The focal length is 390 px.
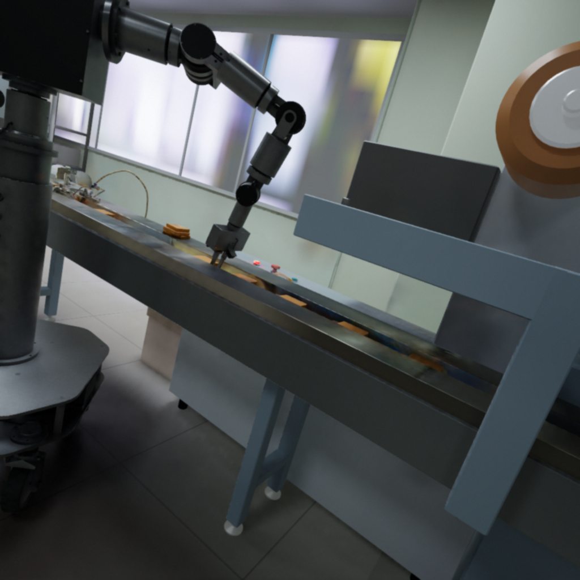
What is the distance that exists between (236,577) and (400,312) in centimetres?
178.7

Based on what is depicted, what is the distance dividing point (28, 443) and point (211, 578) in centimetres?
64.3

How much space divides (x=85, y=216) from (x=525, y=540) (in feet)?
5.834

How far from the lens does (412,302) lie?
2502mm

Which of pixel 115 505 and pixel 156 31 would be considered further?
pixel 115 505

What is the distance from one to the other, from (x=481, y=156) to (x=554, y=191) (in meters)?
1.607

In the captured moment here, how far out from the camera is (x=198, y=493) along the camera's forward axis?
141.1 centimetres

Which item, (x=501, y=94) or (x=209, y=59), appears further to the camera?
(x=501, y=94)

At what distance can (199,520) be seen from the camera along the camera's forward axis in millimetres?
1307

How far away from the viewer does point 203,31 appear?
1019mm

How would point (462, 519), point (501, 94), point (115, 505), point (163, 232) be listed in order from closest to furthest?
1. point (462, 519)
2. point (115, 505)
3. point (163, 232)
4. point (501, 94)

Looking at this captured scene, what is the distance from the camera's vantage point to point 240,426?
1623 millimetres

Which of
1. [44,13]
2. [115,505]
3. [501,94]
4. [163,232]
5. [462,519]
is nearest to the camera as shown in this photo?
[462,519]

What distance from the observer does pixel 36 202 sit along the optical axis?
1101 mm

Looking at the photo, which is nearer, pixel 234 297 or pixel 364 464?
pixel 234 297

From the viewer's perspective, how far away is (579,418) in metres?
0.894

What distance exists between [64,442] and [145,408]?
0.372 meters

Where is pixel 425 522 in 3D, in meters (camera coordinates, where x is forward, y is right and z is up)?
(1.226, 0.424, -0.727)

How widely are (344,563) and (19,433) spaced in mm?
1081

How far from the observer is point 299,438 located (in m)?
1.465

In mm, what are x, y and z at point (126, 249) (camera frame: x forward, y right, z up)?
(1358, -568, 140)

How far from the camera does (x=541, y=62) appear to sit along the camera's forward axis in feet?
2.437

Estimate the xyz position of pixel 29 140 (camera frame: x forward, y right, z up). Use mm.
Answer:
(1044, -694, 397)
